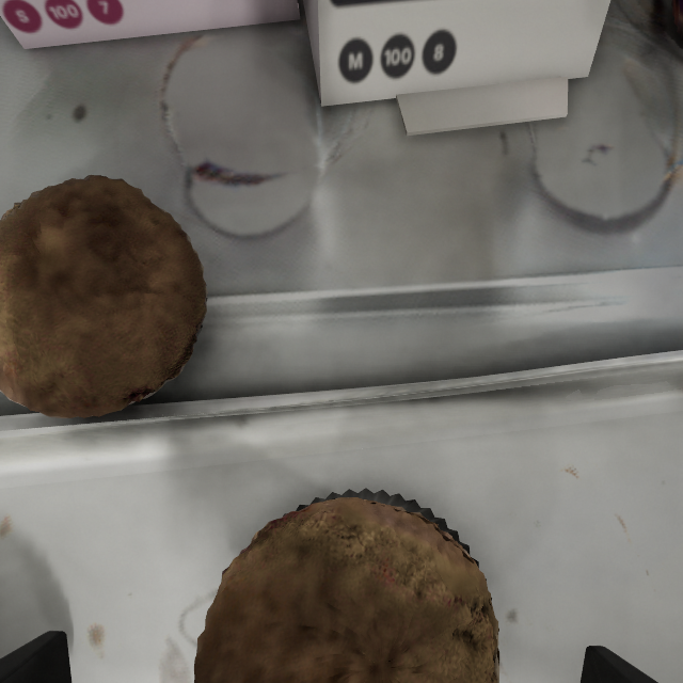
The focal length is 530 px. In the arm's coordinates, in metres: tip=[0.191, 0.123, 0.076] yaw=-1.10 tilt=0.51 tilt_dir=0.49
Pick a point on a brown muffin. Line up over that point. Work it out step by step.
Brown muffin: pixel (137, 275)
Where the gripper would land: (328, 631)
Gap right in the picture ≈ -0.058 m
Gap up in the picture ≈ 0.088 m
Picture right, in the arm's axes = (cos(yaw), sin(yaw)) = (cos(-1.10), sin(-1.10)) = (0.454, -0.891)
Picture up, in the arm's axes = (-sin(yaw), cos(yaw)) = (0.891, 0.454)
Move = gap right × picture right + gap up × picture up = -0.058 × (0.454, -0.891) + 0.088 × (0.891, 0.454) = (0.052, 0.092) m
Goal = tip + move = (0.191, 0.123) + (0.052, 0.092) = (0.243, 0.215) m
Length of the move = √(0.052² + 0.092²) = 0.106 m
Lined up before moving (within 0.02 m)? 0.106 ≥ 0.02, so no
